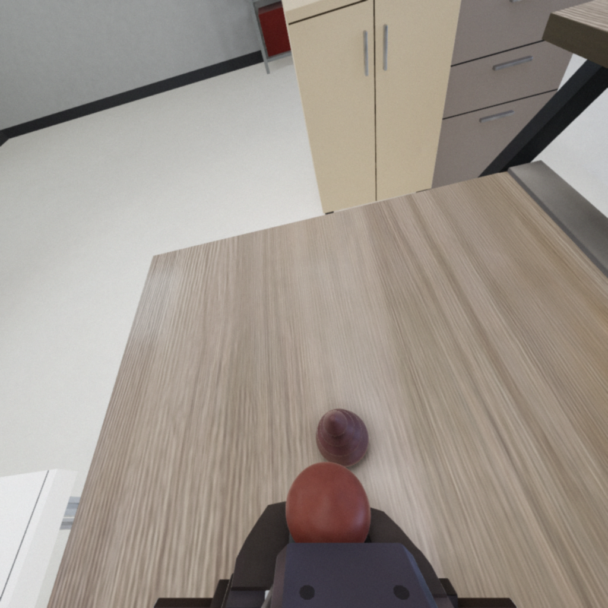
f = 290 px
<question>How far is the surface at 205,323 from where the picture was taken?
A) 28 cm
B) 42 cm</question>
<answer>A)</answer>
<question>distance camera the surface at 446,190
A) 31 cm
B) 15 cm</question>
<answer>A)</answer>
<question>Farther one, the surface at 409,317 or the surface at 230,281?
A) the surface at 230,281
B) the surface at 409,317</question>
<answer>A)</answer>
